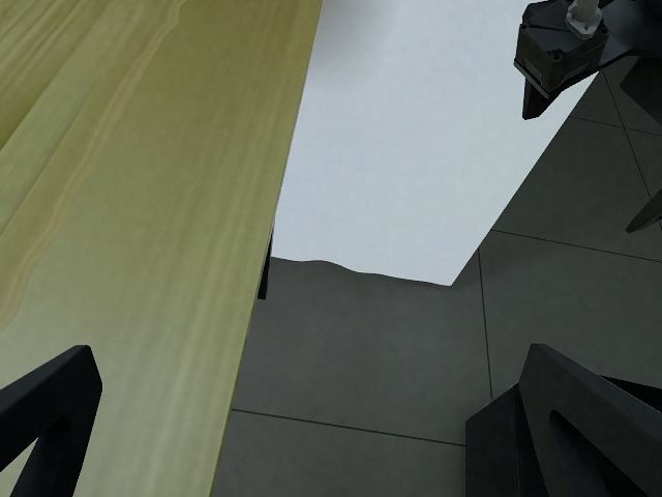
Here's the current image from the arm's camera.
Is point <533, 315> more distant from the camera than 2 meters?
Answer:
Nope.
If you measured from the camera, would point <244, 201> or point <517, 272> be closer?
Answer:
point <244, 201>
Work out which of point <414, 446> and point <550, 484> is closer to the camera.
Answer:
point <550, 484>
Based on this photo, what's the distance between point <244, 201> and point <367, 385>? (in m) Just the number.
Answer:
0.797
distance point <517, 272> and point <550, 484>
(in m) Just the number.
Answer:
1.278
